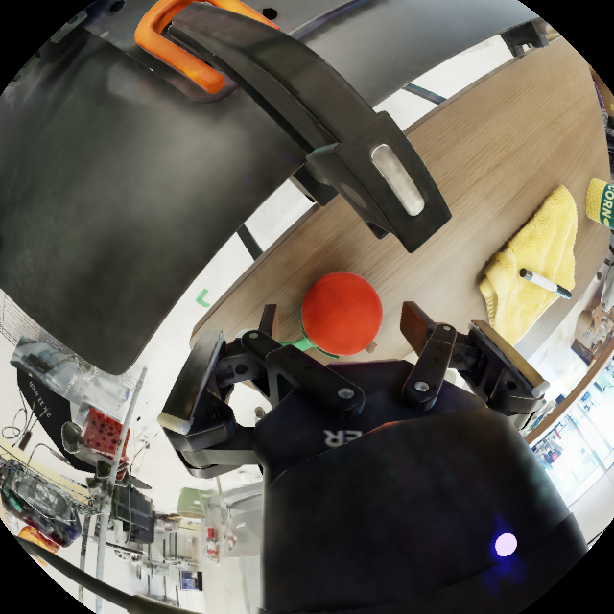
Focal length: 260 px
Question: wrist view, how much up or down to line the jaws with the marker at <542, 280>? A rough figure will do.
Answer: 0.02 m up

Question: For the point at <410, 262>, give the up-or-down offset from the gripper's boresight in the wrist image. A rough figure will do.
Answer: 0.03 m up

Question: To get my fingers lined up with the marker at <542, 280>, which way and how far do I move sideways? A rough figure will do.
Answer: 0.23 m right

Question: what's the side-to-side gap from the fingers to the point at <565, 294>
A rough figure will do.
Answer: 0.30 m right

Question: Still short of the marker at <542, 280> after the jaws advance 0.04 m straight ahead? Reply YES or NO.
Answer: NO

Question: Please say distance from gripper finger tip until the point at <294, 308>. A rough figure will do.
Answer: 0.04 m

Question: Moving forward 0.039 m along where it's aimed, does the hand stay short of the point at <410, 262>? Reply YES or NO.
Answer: NO

